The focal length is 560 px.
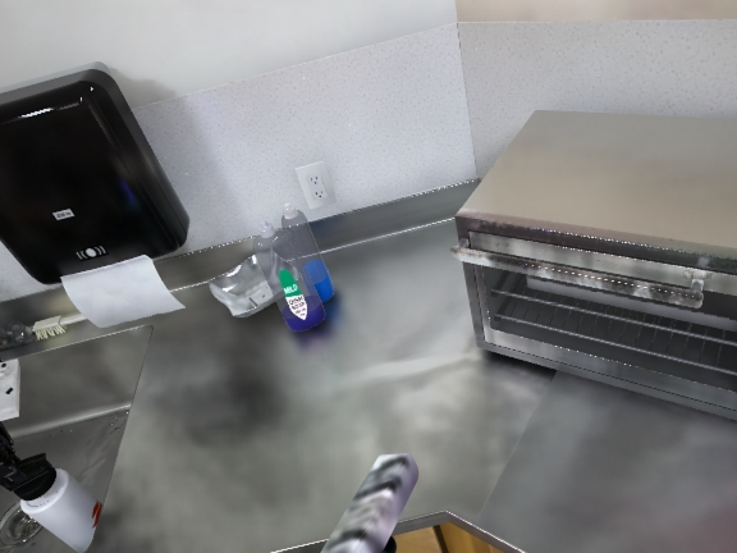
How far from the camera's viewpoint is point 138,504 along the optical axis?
0.991 m

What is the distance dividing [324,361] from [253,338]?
197 mm

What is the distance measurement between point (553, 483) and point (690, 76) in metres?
0.710

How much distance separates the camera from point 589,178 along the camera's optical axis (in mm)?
843

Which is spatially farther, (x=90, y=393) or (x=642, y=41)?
(x=90, y=393)

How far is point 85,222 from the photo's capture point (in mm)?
1093

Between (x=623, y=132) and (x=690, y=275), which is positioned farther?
(x=623, y=132)

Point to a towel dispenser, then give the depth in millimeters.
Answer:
(63, 170), 1026 millimeters

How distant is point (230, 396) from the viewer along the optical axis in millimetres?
1132

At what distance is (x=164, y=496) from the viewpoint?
3.255ft

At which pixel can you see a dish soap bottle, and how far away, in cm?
(307, 309), 118.9 cm

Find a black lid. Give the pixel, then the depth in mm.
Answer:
[30,485], 1050 mm

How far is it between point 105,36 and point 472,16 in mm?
706

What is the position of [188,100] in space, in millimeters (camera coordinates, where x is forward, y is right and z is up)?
(1163, -368, 362)

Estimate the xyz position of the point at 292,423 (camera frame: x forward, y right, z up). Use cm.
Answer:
(104.3, -14.0, -27.2)

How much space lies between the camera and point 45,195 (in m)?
1.052

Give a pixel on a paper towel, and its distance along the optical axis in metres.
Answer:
(110, 302), 1.214 metres

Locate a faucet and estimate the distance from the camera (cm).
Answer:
[8,343], 142.4 cm

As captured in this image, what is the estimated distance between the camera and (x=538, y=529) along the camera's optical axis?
789 mm

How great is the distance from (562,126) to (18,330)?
4.302 feet

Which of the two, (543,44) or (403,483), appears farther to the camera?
(543,44)

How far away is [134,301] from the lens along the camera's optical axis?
48.16 inches
